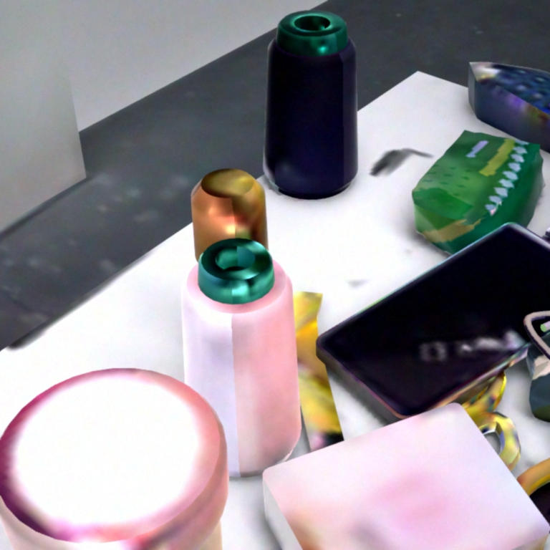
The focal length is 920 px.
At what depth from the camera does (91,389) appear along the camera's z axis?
31.9cm

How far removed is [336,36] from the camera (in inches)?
22.12

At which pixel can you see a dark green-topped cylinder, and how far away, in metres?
(300,49), 0.561 metres

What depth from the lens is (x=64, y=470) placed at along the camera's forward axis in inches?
11.49

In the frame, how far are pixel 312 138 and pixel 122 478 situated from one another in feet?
1.13

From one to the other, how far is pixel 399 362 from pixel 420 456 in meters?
0.07

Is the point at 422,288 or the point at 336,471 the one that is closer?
the point at 336,471

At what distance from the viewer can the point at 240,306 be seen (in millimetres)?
382

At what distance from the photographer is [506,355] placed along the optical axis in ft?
1.55

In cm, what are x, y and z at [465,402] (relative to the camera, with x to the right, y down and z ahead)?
(9.6, 6.4, 46.3)

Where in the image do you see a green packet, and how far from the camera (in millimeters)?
(503,170), 589 millimeters

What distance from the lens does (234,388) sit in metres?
0.40

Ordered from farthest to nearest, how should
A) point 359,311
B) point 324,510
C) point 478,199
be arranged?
1. point 478,199
2. point 359,311
3. point 324,510

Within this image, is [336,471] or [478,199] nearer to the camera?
[336,471]

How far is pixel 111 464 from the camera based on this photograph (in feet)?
0.96

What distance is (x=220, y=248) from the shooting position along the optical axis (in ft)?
1.29

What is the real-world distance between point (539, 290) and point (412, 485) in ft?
0.53

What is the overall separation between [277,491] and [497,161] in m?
0.30

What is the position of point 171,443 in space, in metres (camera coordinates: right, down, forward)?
(-0.034, 0.055, 0.300)
